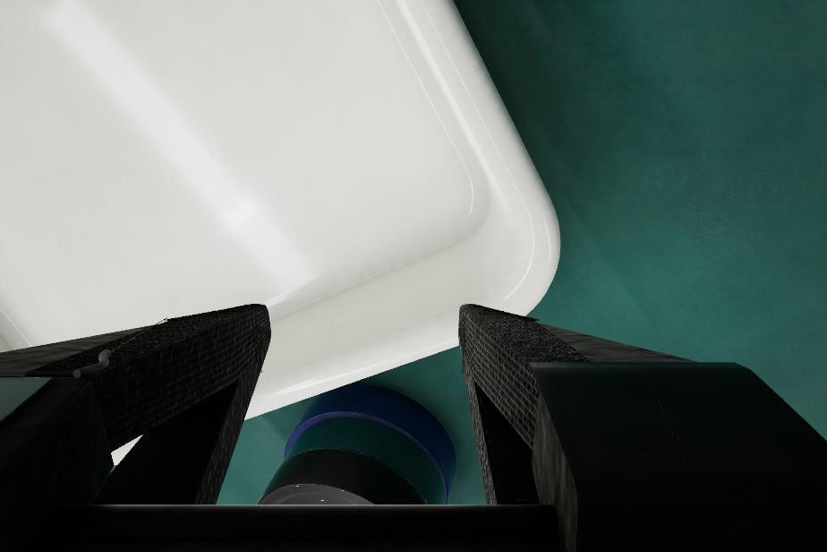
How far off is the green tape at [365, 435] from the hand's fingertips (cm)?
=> 12.3
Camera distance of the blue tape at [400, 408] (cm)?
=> 27.7
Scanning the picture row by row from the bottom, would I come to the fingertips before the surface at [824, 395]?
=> No.
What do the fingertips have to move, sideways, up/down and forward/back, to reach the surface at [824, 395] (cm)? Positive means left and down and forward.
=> -15.8, 6.8, 6.4
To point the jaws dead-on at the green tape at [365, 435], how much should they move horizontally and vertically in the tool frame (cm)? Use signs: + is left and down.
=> 0.8, 9.7
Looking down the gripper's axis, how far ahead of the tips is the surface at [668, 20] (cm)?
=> 8.1
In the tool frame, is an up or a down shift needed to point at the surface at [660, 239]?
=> down
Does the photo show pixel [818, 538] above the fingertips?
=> No.
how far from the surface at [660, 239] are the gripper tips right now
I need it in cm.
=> 12.5
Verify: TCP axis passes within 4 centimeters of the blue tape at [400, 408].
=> No.
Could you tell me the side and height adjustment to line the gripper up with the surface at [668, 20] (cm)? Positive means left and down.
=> -8.6, -5.6
